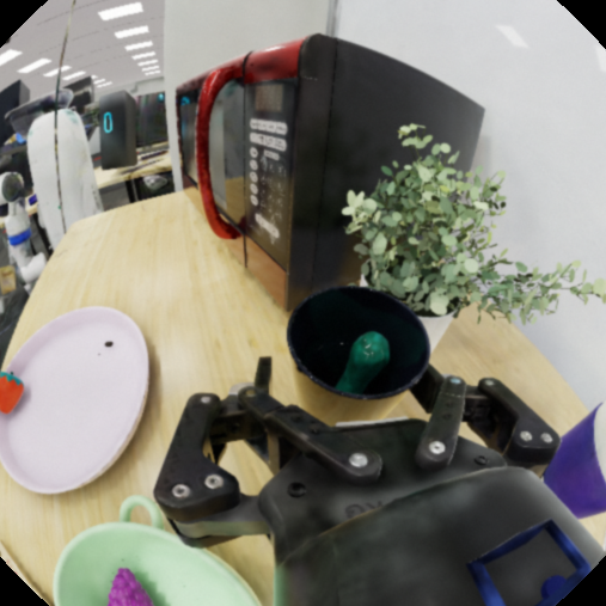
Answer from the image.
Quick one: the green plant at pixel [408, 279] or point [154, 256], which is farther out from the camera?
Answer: point [154, 256]
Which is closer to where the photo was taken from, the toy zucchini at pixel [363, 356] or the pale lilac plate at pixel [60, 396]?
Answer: toy zucchini
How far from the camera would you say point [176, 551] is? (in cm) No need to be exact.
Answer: 13
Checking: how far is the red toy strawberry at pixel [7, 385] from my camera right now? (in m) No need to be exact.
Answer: 0.17
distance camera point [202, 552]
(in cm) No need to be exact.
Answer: 10
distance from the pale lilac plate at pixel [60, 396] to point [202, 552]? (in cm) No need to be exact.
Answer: 25
